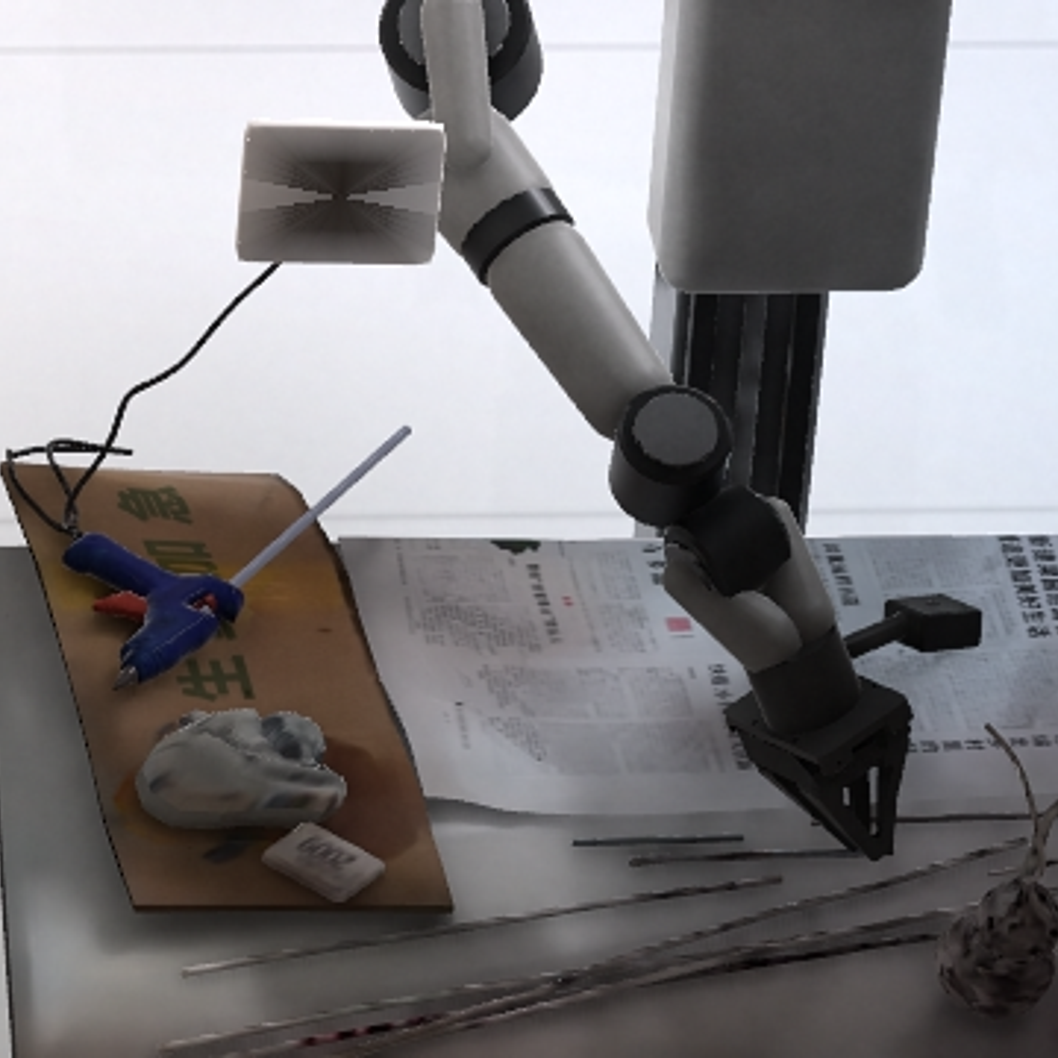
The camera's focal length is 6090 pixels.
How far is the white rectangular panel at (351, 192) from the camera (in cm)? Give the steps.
Real size ~ 10.9 cm
Edge pixels: (238, 190), (440, 194)
Apparent size = sqrt((440 - 238)**2 + (194 - 190)**2) = 202 px
Depth = focal length * real size / apparent size = 6090 * 10.9 / 202 = 328.6 cm
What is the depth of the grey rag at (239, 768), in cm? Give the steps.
Real size ~ 10.8 cm
Edge pixels: (141, 768), (328, 768)
Apparent size = 328 - 141 = 187 px
Depth = focal length * real size / apparent size = 6090 * 10.8 / 187 = 351.7 cm
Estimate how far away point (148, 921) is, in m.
3.411
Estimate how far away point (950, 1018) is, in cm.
336.0
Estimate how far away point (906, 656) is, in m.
3.649
